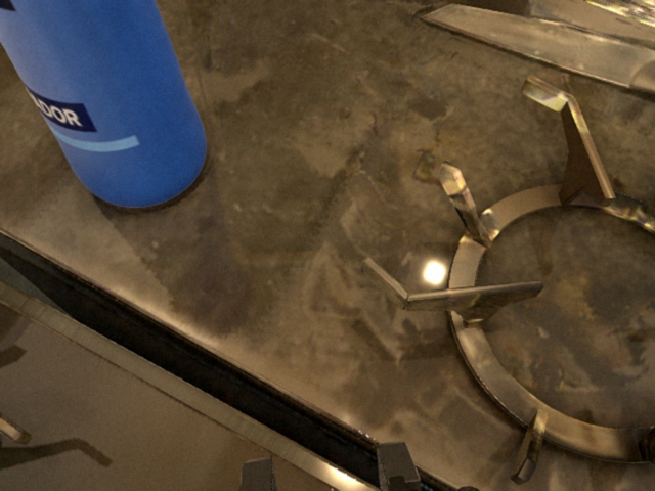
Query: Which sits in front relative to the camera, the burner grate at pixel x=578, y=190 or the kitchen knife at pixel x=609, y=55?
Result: The burner grate.
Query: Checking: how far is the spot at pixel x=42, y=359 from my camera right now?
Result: Around 29.8 centimeters.
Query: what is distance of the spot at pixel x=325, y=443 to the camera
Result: Around 48.7 centimeters.
